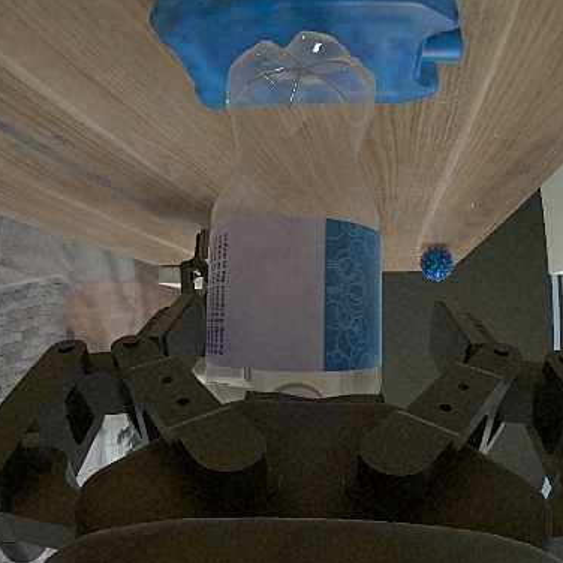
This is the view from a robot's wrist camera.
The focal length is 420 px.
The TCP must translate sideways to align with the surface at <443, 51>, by 0.059 m right.
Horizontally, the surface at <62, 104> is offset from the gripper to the left.
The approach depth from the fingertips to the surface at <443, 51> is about 0.051 m.
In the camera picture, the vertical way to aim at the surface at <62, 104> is up.
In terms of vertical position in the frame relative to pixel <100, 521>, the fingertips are further up.
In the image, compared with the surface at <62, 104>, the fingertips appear lower.
